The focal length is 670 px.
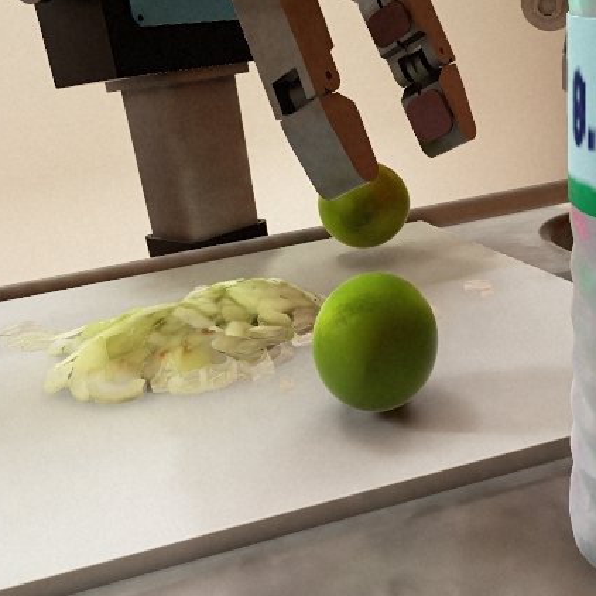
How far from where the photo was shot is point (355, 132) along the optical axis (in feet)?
1.234

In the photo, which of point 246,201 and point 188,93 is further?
point 246,201

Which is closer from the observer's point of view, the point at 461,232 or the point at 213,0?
the point at 461,232

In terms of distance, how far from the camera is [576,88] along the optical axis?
0.491 ft

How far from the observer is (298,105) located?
0.379 metres

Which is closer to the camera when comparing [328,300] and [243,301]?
[328,300]

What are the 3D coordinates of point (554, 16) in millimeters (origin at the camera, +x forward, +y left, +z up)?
(1010, -379, 415)

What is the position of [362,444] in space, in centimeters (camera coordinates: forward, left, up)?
(25.4, -2.5, -5.6)

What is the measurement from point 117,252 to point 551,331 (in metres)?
1.944

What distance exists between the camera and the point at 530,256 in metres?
0.477

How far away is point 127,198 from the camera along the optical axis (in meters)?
2.098

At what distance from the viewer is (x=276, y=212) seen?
222.3 centimetres

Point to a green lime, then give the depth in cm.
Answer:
(358,345), 24.3 cm

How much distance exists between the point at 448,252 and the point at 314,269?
9.7 centimetres

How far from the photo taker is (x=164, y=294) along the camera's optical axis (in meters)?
0.477

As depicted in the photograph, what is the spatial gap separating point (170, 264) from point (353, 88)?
176.4 cm

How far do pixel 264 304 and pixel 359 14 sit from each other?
6.407 feet

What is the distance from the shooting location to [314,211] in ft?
7.391
